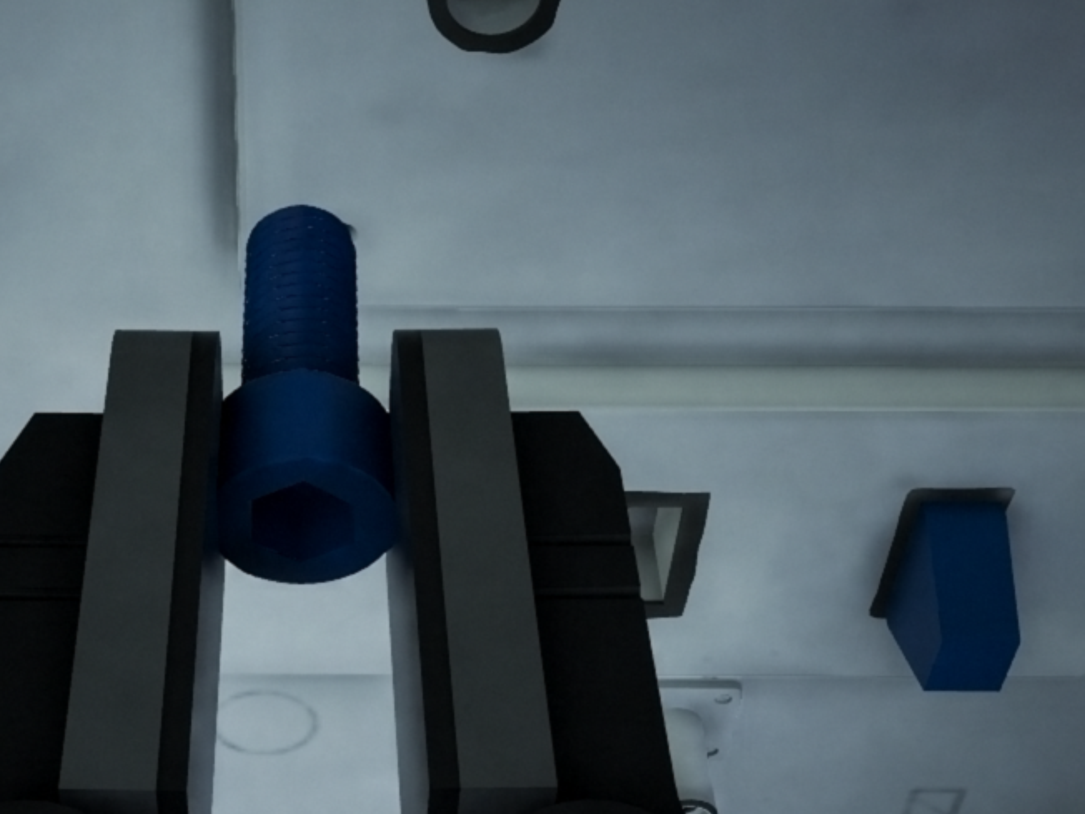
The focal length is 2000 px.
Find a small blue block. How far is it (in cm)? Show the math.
Position in the image: (959, 570)
Opposite edges: (952, 501), (952, 690)
Apparent size = 690 - 501 = 189 px
Real size ≈ 2.2 cm
Depth = focal length * real size / apparent size = 2000 * 2.2 / 189 = 23.3 cm
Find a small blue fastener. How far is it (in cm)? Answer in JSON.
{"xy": [318, 510], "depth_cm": 13.6}
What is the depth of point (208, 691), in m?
0.122
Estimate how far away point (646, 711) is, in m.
0.111
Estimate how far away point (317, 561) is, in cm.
13.3
